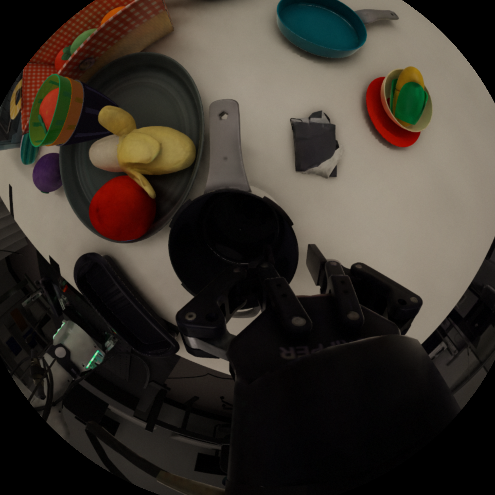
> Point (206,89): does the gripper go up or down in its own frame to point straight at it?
up
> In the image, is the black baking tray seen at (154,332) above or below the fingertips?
below
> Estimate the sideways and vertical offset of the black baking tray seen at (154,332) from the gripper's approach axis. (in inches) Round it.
9 inches to the left, 9 inches down
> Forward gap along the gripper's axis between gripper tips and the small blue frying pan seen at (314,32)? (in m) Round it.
0.06 metres
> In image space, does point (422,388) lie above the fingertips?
no
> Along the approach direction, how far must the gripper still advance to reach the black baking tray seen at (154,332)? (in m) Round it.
0.07 metres
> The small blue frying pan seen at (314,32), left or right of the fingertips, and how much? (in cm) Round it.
4 centimetres to the right
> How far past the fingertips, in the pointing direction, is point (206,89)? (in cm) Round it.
6 centimetres
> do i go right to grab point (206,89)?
no
